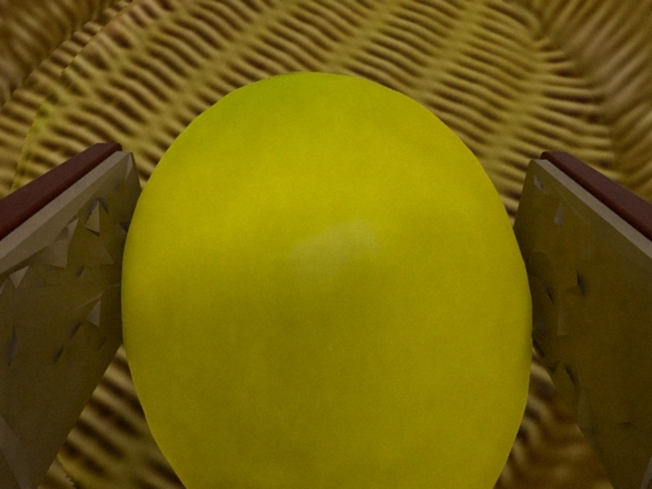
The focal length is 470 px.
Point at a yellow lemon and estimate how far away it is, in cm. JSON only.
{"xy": [408, 320], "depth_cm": 4.4}
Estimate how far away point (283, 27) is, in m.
0.17
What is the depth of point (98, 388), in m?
0.12
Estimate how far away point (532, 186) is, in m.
0.06
